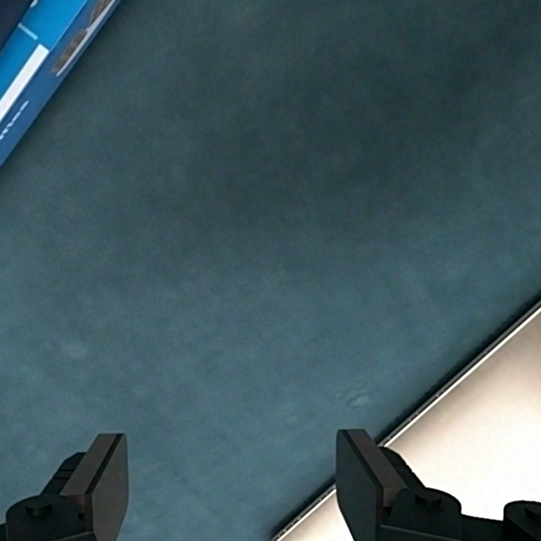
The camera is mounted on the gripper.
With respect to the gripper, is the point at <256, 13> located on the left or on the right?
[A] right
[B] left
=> A
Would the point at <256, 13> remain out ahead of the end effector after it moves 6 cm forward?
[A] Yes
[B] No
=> A
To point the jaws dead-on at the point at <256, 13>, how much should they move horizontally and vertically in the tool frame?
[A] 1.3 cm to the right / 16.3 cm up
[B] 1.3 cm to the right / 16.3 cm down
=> A
